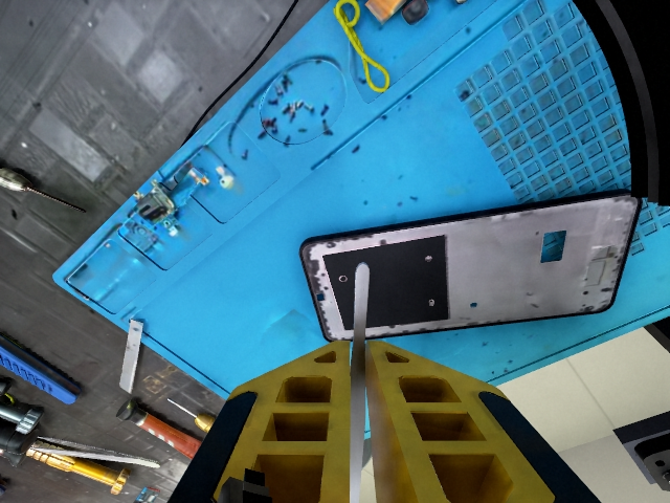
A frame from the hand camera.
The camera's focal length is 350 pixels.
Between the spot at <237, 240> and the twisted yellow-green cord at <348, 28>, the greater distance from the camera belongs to the spot at <237, 240>.
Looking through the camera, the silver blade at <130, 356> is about 24 cm away.
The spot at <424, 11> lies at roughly 13 cm from the camera.
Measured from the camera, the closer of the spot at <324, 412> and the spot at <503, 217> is the spot at <324, 412>.
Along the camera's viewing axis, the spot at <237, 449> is 6 cm out.
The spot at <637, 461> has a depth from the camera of 29 cm.
